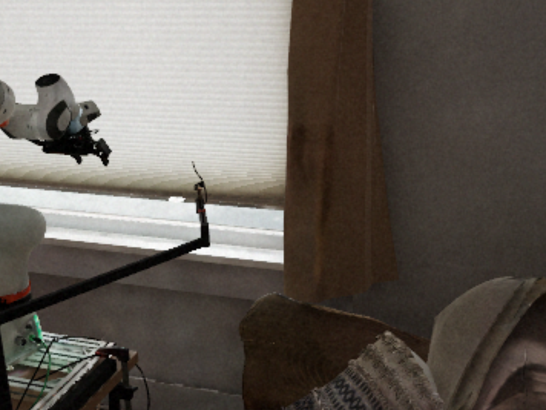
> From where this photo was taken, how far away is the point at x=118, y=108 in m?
2.51 metres
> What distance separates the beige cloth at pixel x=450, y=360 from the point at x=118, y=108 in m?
1.32 metres
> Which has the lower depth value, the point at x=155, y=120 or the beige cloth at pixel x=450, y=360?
the beige cloth at pixel x=450, y=360
